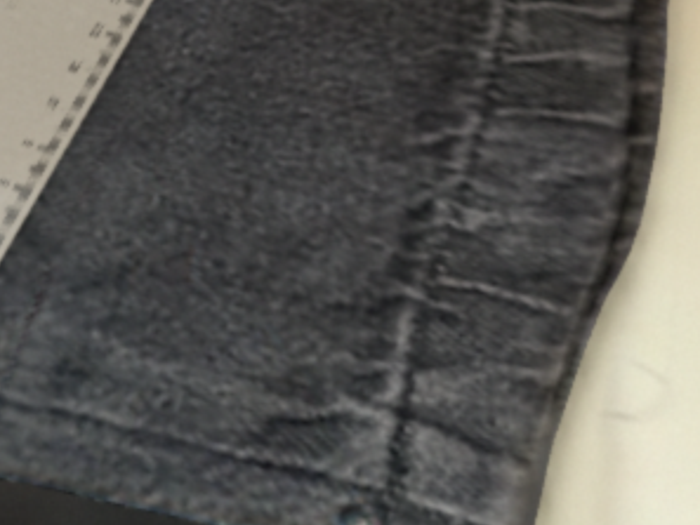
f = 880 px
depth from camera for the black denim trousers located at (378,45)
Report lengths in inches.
The black denim trousers located at (378,45) lie at roughly 7.4 inches from the camera.
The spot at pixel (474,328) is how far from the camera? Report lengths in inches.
The range from the camera to the spot at pixel (474,328) is 6.4 inches.
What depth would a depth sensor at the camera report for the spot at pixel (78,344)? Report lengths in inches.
The z-distance from the camera to the spot at pixel (78,344) is 6.0 inches.
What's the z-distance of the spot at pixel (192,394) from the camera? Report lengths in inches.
The image puts the spot at pixel (192,394) at a depth of 5.9 inches.
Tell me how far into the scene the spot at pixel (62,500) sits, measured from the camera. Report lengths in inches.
The range from the camera to the spot at pixel (62,500) is 33.2 inches.
